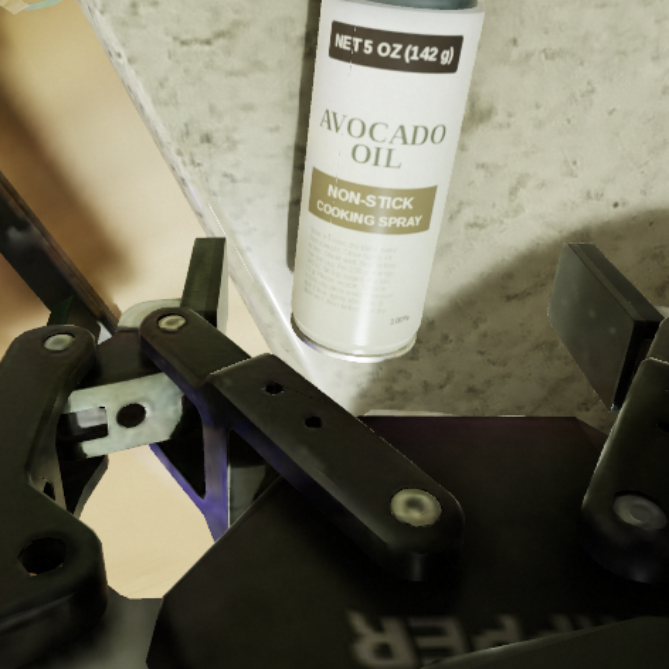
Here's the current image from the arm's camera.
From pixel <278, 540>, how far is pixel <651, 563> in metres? 0.040 m
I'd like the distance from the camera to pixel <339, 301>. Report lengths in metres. 0.242 m
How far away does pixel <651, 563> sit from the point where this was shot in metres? 0.079 m
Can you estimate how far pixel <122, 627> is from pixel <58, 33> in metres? 1.088 m
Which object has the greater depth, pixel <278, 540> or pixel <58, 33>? pixel <58, 33>
